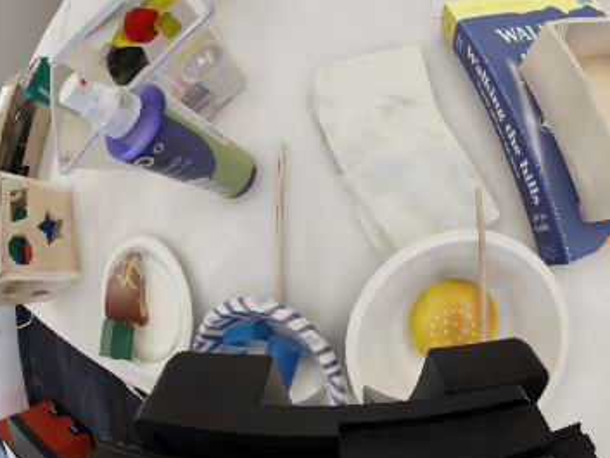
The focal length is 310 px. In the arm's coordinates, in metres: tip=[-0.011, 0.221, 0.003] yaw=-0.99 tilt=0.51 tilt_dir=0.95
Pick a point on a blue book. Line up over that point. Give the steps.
Blue book: pixel (536, 158)
Where the gripper would land: (357, 365)
Gap right in the image: about 0.135 m
Gap up in the image: about 0.136 m
Image right, in the arm's axes = (cos(yaw), sin(yaw)) = (cos(-0.99), sin(-0.99)) = (0.549, -0.836)
Image up, in the arm's axes = (-sin(yaw), cos(yaw)) = (0.836, 0.549)
Move = gap right * image right + gap up * image up = 0.135 * (0.549, -0.836) + 0.136 * (0.836, 0.549) = (0.188, -0.038) m
Target = tip + move = (-0.011, 0.221) + (0.188, -0.038) = (0.177, 0.183) m
Length of the move = sqrt(0.188^2 + (-0.038)^2) = 0.192 m
Lined up to begin with (within 0.02 m)? 0.192 >= 0.02, so no
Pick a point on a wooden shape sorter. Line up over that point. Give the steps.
Wooden shape sorter: pixel (18, 287)
Where the gripper would land: (357, 365)
Gap right in the image: about -0.433 m
Gap up in the image: about 0.042 m
Image right, in the arm's axes = (cos(yaw), sin(yaw)) = (cos(-0.99), sin(-0.99)) = (0.549, -0.836)
Image up, in the arm's axes = (-sin(yaw), cos(yaw)) = (0.836, 0.549)
Move = gap right * image right + gap up * image up = -0.433 * (0.549, -0.836) + 0.042 * (0.836, 0.549) = (-0.203, 0.385) m
Target = tip + move = (-0.011, 0.221) + (-0.203, 0.385) = (-0.214, 0.606) m
Length of the move = sqrt((-0.203)^2 + 0.385^2) = 0.435 m
Lined up to begin with (within 0.02 m)? 0.435 >= 0.02, so no
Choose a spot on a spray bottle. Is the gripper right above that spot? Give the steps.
Spray bottle: pixel (204, 149)
Where the gripper would land: (357, 365)
Gap right in the image: about -0.096 m
Gap up in the image: about 0.148 m
Image right, in the arm's axes = (cos(yaw), sin(yaw)) = (cos(-0.99), sin(-0.99)) = (0.549, -0.836)
Image up, in the arm's axes = (-sin(yaw), cos(yaw)) = (0.836, 0.549)
Move = gap right * image right + gap up * image up = -0.096 * (0.549, -0.836) + 0.148 * (0.836, 0.549) = (0.071, 0.162) m
Target = tip + move = (-0.011, 0.221) + (0.071, 0.162) = (0.060, 0.383) m
Length of the move = sqrt(0.071^2 + 0.162^2) = 0.177 m
Lined up (within 0.02 m)? 0.177 >= 0.02, so no
